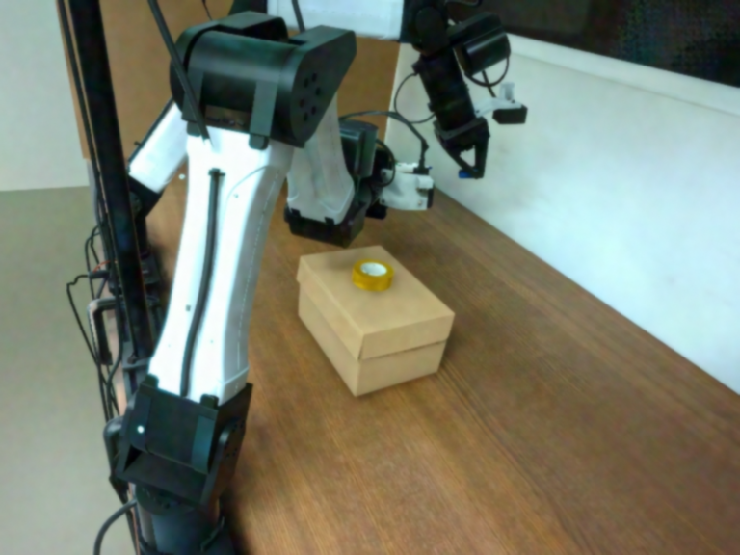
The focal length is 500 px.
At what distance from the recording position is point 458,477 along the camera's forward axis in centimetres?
55.6

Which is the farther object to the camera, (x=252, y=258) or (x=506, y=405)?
(x=506, y=405)

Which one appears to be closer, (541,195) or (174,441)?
(174,441)

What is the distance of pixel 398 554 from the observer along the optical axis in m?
0.473

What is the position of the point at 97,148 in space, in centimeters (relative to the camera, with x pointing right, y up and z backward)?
(-25.9, 12.2, -47.6)

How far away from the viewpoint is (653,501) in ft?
1.840

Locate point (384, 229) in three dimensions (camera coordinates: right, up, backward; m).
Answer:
(0.032, 0.102, -1.076)

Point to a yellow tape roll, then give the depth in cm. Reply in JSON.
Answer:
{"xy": [375, 274], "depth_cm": 69.8}

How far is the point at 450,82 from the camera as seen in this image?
718mm

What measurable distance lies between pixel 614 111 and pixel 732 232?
27.8 centimetres

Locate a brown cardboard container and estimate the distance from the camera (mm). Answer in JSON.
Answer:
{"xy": [333, 308], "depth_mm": 644}

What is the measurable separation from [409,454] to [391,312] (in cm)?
16.9

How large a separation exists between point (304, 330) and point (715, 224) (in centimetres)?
62.6

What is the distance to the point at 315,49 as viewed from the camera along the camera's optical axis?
336mm

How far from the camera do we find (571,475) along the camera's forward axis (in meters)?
0.577

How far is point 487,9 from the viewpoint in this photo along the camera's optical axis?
1.137 meters

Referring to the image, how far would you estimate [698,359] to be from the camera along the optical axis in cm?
79.0

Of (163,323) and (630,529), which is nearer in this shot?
(630,529)

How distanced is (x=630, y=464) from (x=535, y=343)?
229 mm
